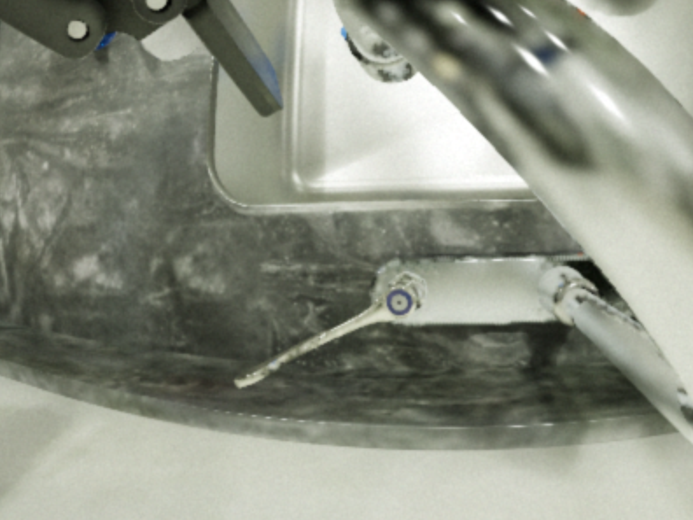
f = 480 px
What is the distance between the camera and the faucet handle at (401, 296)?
approximately 11.0 inches
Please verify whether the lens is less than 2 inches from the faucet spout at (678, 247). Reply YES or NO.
YES
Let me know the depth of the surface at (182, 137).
approximately 15.0 inches
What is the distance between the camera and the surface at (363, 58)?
approximately 4.9 inches
